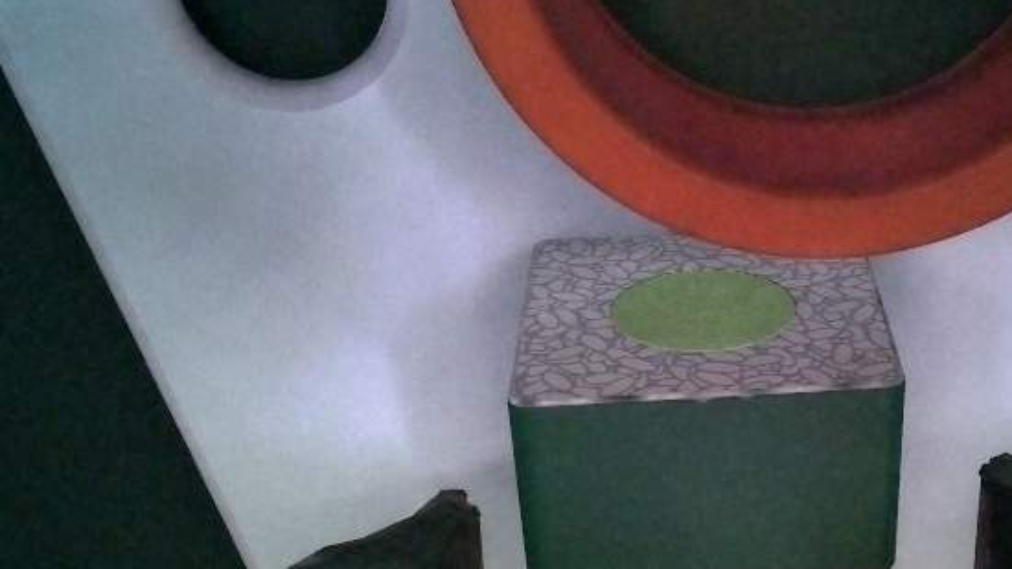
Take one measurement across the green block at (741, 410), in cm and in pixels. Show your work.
Physical size ≈ 3.6 cm
Endpoints: (509, 418), (903, 405)
Size in pixels = √((903 - 509)² + (418 - 405)²) = 394 px
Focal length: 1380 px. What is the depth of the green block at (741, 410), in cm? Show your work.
Depth = focal length × physical size / size in pixels = 1380 × 3.6 / 394 = 12.6 cm
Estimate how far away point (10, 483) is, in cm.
18.1
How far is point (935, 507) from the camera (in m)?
0.18
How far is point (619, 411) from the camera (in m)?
0.12
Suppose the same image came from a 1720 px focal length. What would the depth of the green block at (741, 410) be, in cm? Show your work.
Depth = focal length × physical size / size in pixels = 1720 × 3.6 / 394 = 15.7 cm
